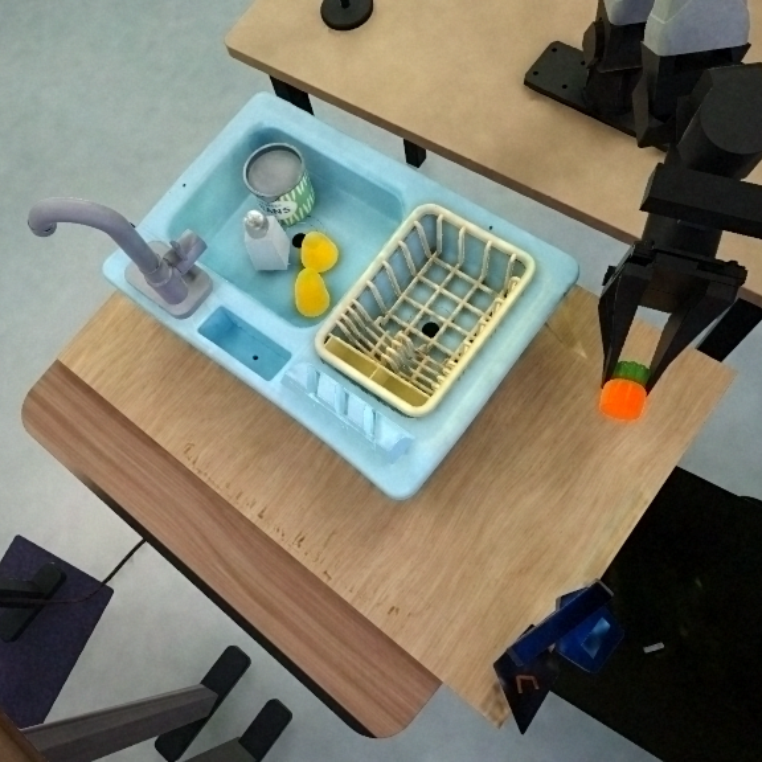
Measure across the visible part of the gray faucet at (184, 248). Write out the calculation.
True span ≈ 3.6 cm
Endpoints: (171, 264), (197, 234)
Span in pixels = √((197 − 171)² + (264 − 234)²) = 40 px
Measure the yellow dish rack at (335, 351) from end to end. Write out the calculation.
True span ≈ 18.5 cm
Endpoints: (363, 387), (482, 228)
Span in pixels = √((482 − 363)² + (387 − 228)²) = 199 px
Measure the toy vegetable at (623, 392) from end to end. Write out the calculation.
True span ≈ 5.0 cm
Endpoints: (617, 419), (632, 361)
Span in pixels = √((632 − 617)² + (419 − 361)²) = 60 px
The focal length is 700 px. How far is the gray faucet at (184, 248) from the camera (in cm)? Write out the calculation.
Distance = focal length × true span ÷ span in pixels = 700 × 3.6 ÷ 40 = 63.0 cm
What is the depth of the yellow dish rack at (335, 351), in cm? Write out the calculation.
Distance = focal length × true span ÷ span in pixels = 700 × 18.5 ÷ 199 = 65.1 cm
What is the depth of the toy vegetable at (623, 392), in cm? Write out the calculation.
Distance = focal length × true span ÷ span in pixels = 700 × 5.0 ÷ 60 = 58.3 cm
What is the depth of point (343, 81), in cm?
90.7
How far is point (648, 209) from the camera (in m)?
0.49
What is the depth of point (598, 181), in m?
0.80
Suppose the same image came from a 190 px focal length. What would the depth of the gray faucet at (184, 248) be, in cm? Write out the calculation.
Distance = focal length × true span ÷ span in pixels = 190 × 3.6 ÷ 40 = 17.1 cm
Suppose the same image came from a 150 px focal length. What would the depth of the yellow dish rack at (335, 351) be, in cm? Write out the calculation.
Distance = focal length × true span ÷ span in pixels = 150 × 18.5 ÷ 199 = 13.9 cm
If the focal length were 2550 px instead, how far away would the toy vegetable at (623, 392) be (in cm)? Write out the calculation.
Distance = focal length × true span ÷ span in pixels = 2550 × 5.0 ÷ 60 = 212.5 cm
